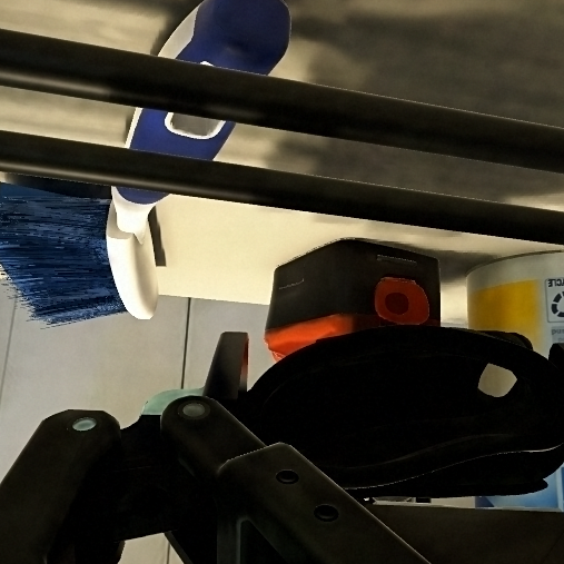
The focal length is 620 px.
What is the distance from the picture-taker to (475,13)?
152 millimetres

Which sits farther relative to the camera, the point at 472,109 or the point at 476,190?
the point at 476,190

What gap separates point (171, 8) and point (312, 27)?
36 millimetres

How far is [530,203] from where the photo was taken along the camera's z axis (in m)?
0.28

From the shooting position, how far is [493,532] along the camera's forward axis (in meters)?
0.09

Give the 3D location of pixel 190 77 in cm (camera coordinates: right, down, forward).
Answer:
(-1.6, -3.6, 10.9)

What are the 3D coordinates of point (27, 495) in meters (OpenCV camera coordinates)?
(-0.037, 0.031, 0.092)

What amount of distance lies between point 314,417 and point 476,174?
11.7 centimetres

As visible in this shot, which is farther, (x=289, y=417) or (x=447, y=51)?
(x=289, y=417)

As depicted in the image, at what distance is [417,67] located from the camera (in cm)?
17.6

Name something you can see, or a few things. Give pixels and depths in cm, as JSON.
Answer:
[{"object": "black wire rack", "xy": [23, 69], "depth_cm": 10.3}]

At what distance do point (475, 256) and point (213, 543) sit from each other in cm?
28.5

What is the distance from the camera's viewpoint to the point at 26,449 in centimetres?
10.2

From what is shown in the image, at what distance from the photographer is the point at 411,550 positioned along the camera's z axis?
7.8 cm

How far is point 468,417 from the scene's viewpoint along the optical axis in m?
0.18

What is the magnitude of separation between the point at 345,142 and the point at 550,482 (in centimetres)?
21.2

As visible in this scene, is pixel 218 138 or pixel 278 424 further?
pixel 278 424

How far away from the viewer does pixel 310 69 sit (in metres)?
0.18
